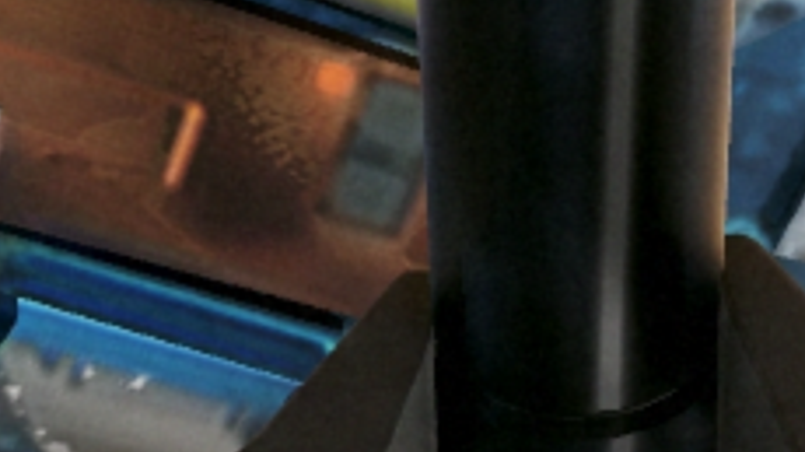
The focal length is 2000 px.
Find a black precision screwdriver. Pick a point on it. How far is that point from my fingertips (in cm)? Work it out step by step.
Where the fingertips would meet: at (575, 326), depth: about 14.0 cm
Black precision screwdriver: at (586, 22), depth: about 10.5 cm
Forward = object depth - fingertip depth = 10.5 - 14.0 = -3.5 cm
Right of the fingertips: about 0.0 cm
Down from the fingertips: about -2.1 cm
Distance = sqrt(forward^2 + right^2 + down^2) = sqrt((-3.5)^2 + 0.0^2 + (-2.1)^2) = 4.1 cm
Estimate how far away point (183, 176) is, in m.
0.188
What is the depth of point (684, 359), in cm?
12.0
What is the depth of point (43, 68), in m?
0.182
